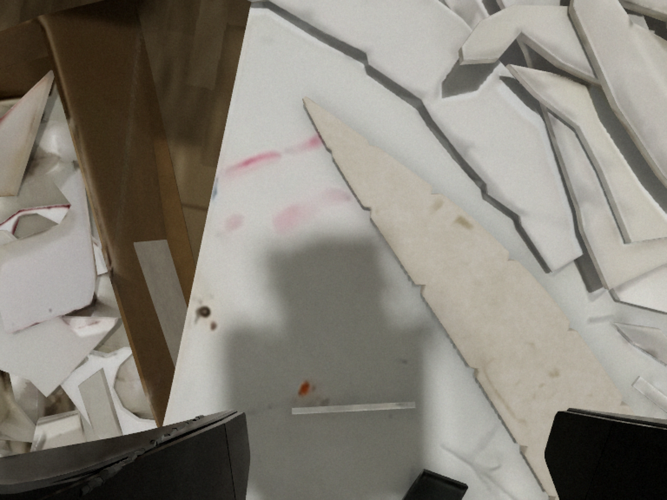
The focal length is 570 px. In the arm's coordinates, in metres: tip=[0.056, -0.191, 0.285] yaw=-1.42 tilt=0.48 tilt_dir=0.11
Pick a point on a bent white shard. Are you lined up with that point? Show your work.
Bent white shard: pixel (544, 23)
Where the gripper would land: (343, 276)
Gap right in the image ≈ 0.092 m
Gap up in the image ≈ 0.124 m
Image right, in the arm's axes = (cos(yaw), sin(yaw)) = (cos(-1.42), sin(-1.42)) = (0.150, -0.989)
Image up, in the arm's axes = (-sin(yaw), cos(yaw)) = (0.989, 0.150)
Move = gap right × image right + gap up × image up = 0.092 × (0.150, -0.989) + 0.124 × (0.989, 0.150) = (0.136, -0.072) m
New position = tip + move = (0.056, -0.191) + (0.136, -0.072) = (0.192, -0.263) m
Distance to move = √(0.136² + (-0.072)²) = 0.154 m
Lined up (within 0.02 m)? 0.154 ≥ 0.02, so no
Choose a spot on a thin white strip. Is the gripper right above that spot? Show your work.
Thin white strip: pixel (319, 410)
Where the gripper would land: (343, 276)
Gap right in the image ≈ -0.014 m
Gap up in the image ≈ -0.077 m
Image right, in the arm's axes = (cos(yaw), sin(yaw)) = (cos(-1.42), sin(-1.42)) = (0.150, -0.989)
Image up, in the arm's axes = (-sin(yaw), cos(yaw)) = (0.989, 0.150)
Move = gap right × image right + gap up × image up = -0.014 × (0.150, -0.989) + (-0.077) × (0.989, 0.150) = (-0.078, 0.002) m
New position = tip + move = (0.056, -0.191) + (-0.078, 0.002) = (-0.022, -0.189) m
Distance to move = √((-0.078)² + 0.002²) = 0.078 m
Lined up (within 0.02 m)? 0.078 ≥ 0.02, so no
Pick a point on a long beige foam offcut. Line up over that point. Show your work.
Long beige foam offcut: pixel (461, 285)
Where the gripper would land: (343, 276)
Gap right in the image ≈ 0.065 m
Gap up in the image ≈ -0.004 m
Image right, in the arm's axes = (cos(yaw), sin(yaw)) = (cos(-1.42), sin(-1.42)) = (0.150, -0.989)
Image up, in the arm's axes = (-sin(yaw), cos(yaw)) = (0.989, 0.150)
Move = gap right × image right + gap up × image up = 0.065 × (0.150, -0.989) + (-0.004) × (0.989, 0.150) = (0.006, -0.065) m
New position = tip + move = (0.056, -0.191) + (0.006, -0.065) = (0.062, -0.256) m
Distance to move = √(0.006² + (-0.065)²) = 0.065 m
Lined up before moving (within 0.02 m)? 0.065 ≥ 0.02, so no
